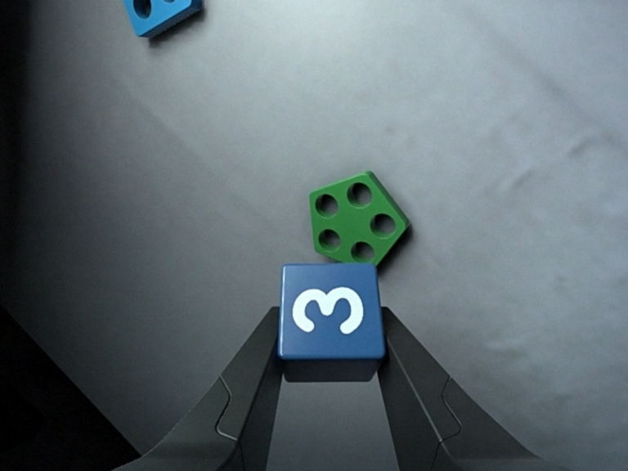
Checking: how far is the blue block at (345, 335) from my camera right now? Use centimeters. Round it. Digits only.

10

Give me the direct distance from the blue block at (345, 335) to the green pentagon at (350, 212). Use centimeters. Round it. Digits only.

10

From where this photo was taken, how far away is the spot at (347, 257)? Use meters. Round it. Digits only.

0.20

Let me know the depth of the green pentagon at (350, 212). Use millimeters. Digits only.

189

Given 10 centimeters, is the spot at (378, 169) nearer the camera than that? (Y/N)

N

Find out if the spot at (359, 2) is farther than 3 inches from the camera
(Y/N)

Y

